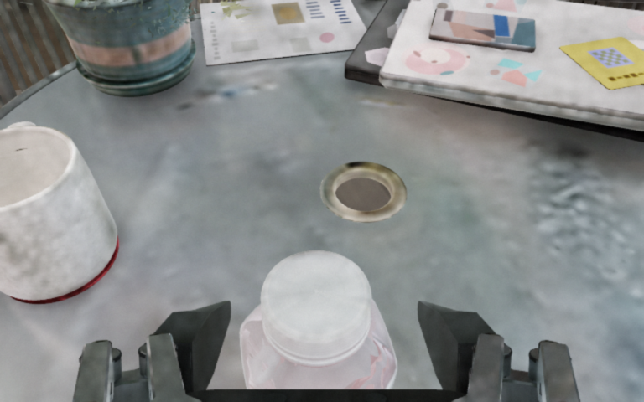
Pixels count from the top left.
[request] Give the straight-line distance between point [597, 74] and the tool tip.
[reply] 16.8 inches
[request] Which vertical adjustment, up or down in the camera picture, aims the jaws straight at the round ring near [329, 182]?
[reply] up
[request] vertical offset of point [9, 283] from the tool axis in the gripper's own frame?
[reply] 1.5 inches down
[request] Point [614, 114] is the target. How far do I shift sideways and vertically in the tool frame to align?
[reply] 10.2 inches to the right, 3.2 inches up
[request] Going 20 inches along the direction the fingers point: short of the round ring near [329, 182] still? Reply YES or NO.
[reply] NO
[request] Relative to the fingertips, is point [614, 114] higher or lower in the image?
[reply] higher
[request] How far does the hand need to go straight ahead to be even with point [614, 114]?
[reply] 10.7 inches
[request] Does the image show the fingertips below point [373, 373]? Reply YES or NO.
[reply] NO
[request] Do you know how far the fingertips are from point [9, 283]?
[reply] 10.5 inches
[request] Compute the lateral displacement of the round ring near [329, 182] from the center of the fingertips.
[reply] 0.2 inches to the right
